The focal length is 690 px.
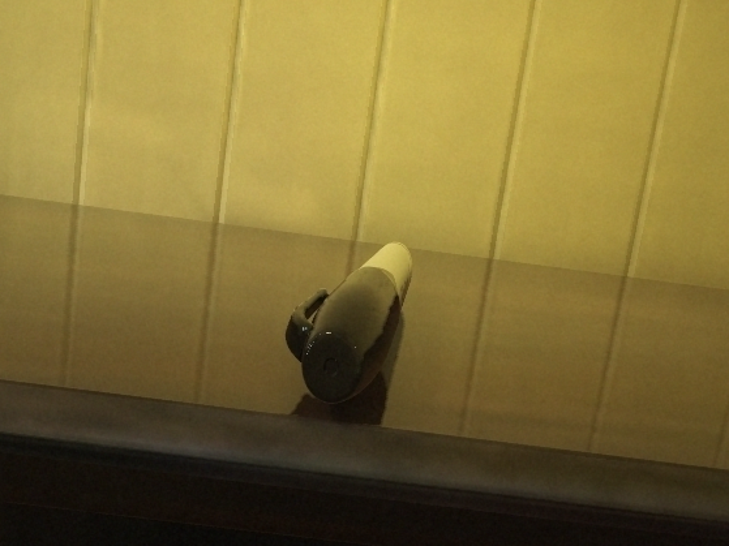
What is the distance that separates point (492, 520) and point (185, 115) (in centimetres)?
32.6

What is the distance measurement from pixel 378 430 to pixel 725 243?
36.9 cm

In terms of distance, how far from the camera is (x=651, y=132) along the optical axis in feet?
1.352

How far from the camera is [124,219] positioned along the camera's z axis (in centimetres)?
34.9

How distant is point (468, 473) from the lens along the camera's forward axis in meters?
0.127

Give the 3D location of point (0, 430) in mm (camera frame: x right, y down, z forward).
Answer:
(-64, 28, 121)

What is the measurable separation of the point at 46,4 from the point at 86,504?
0.342m

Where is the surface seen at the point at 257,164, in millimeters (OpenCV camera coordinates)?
(-63, -64, 405)

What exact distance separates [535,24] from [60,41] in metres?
0.273

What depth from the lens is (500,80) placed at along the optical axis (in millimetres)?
403

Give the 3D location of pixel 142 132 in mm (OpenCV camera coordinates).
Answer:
(-130, -82, 399)

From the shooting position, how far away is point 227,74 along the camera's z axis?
396 millimetres

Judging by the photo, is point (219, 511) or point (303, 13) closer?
point (219, 511)

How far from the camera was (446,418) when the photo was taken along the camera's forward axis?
0.139 metres

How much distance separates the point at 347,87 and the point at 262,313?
0.233 meters

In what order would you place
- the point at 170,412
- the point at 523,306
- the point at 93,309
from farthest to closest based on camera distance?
the point at 523,306, the point at 93,309, the point at 170,412

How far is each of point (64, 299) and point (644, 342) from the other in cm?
18.3

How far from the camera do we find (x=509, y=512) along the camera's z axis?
5.16 inches

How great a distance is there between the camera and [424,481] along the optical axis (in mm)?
125

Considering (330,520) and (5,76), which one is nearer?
(330,520)

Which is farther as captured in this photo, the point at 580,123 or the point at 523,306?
the point at 580,123

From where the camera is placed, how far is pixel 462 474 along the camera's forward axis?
12.7 centimetres

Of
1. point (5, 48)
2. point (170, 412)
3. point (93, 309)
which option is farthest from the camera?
point (5, 48)
